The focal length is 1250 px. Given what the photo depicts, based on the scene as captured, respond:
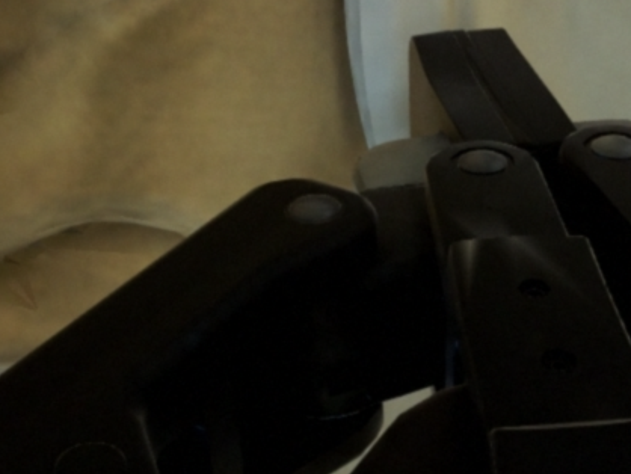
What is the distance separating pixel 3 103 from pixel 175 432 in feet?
0.431

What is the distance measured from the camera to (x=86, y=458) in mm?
89

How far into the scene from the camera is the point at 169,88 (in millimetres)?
213

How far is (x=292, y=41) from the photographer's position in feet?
0.695

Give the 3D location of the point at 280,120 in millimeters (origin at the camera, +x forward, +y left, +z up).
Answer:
(219, 6, 20)

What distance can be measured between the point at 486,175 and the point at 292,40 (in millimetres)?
95

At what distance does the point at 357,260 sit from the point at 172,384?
2.5 cm

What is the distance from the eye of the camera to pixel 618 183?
0.121 m

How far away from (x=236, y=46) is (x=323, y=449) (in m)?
0.102

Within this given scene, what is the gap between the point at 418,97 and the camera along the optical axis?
0.162m

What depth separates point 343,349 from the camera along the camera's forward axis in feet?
0.395

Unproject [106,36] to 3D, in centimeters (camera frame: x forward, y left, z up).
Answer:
(21.2, 3.6, 3.4)

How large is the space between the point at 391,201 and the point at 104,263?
0.113 m

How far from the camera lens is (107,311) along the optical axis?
4.19 inches

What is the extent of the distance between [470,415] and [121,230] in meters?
0.147

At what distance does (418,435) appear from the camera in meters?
0.095

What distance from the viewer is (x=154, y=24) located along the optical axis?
0.689ft

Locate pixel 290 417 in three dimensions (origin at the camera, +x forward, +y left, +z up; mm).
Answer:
(129, 3, -18)
